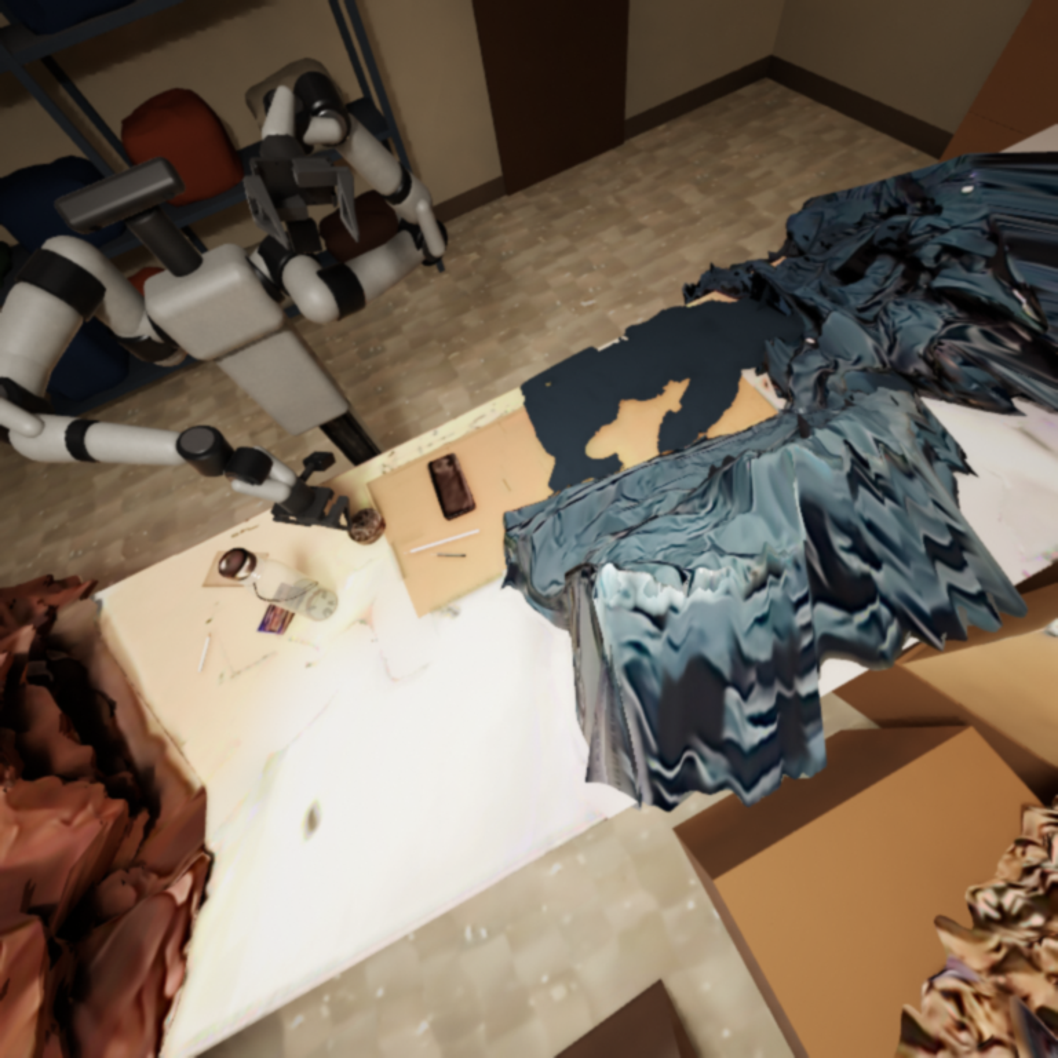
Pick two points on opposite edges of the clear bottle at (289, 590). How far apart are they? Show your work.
Physical size ≈ 7.2 cm
Edge pixels: (281, 607), (299, 571)
Size in the image = √((299 - 281)² + (607 - 571)²) = 40 px
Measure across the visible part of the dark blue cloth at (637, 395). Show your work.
Physical size ≈ 68.8 cm
Edge pixels: (541, 445), (800, 313)
Size in the image = √((800 - 541)² + (445 - 313)²) = 291 px
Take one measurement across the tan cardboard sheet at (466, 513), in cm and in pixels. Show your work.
Physical size ≈ 40.0 cm
Edge pixels: (391, 550), (550, 473)
Size in the image = √((550 - 391)² + (550 - 473)²) = 177 px
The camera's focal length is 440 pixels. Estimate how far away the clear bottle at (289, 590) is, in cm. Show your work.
Distance = focal length × physical size / size in the image = 440 × 7.2 / 40 = 79.2 cm
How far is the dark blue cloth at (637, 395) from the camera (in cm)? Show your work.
Distance = focal length × physical size / size in the image = 440 × 68.8 / 291 = 104.0 cm
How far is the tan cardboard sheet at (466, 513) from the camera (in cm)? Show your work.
Distance = focal length × physical size / size in the image = 440 × 40.0 / 177 = 99.4 cm
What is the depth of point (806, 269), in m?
1.07
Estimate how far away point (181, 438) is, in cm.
65.9
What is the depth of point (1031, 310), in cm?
77.8
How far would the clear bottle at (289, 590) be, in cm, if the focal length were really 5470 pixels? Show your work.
Distance = focal length × physical size / size in the image = 5470 × 7.2 / 40 = 984.6 cm
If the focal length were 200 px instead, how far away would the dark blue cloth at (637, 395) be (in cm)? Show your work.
Distance = focal length × physical size / size in the image = 200 × 68.8 / 291 = 47.3 cm
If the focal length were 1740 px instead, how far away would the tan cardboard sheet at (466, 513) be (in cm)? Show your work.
Distance = focal length × physical size / size in the image = 1740 × 40.0 / 177 = 393.2 cm
